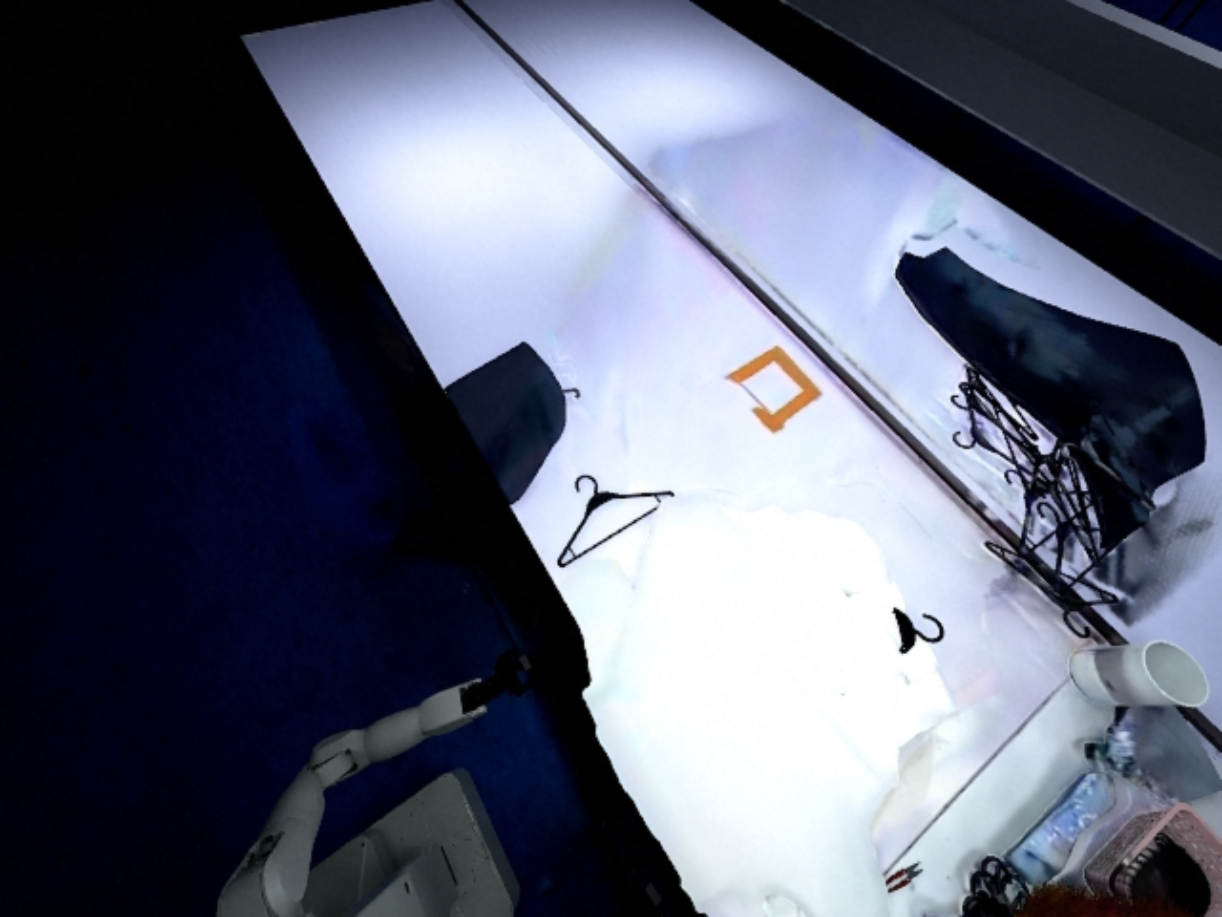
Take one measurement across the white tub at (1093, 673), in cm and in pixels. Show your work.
Actual size ≈ 15.9 cm
Edges: (1139, 704), (1140, 644)
Size in pixels = √((1140 - 1139)² + (704 - 644)²) = 60 px
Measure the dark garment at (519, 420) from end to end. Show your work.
Actual size ≈ 40.1 cm
Edges: (475, 447), (576, 388)
Size in pixels = √((576 - 475)² + (447 - 388)²) = 117 px
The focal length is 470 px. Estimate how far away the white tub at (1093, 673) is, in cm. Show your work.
Distance = focal length × actual size / size in pixels = 470 × 15.9 / 60 = 124.5 cm
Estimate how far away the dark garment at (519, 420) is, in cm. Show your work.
Distance = focal length × actual size / size in pixels = 470 × 40.1 / 117 = 161.1 cm
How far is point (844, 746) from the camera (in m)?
1.127
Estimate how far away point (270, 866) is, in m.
0.894
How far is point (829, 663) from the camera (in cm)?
117.6
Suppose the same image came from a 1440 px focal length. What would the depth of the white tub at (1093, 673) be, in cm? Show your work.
Distance = focal length × actual size / size in pixels = 1440 × 15.9 / 60 = 381.6 cm
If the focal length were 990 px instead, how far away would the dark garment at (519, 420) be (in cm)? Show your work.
Distance = focal length × actual size / size in pixels = 990 × 40.1 / 117 = 339.3 cm
